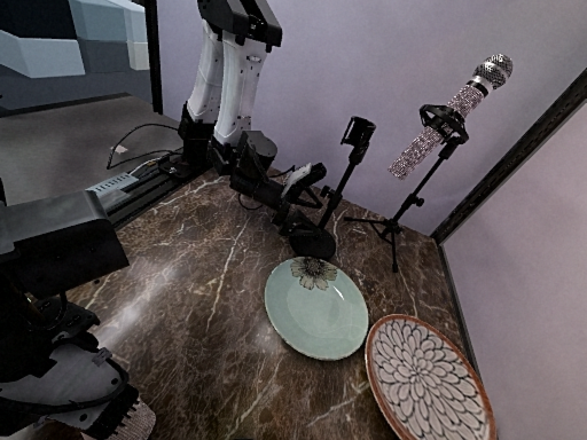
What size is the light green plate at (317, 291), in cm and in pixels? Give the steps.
True size ≈ 19.6 cm
Opposite edges: (275, 268), (357, 349)
Size in the image = √((357 − 275)² + (349 − 268)²) = 115 px
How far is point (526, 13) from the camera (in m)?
0.467
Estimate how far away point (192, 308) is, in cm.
37.9
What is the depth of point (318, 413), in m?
0.326
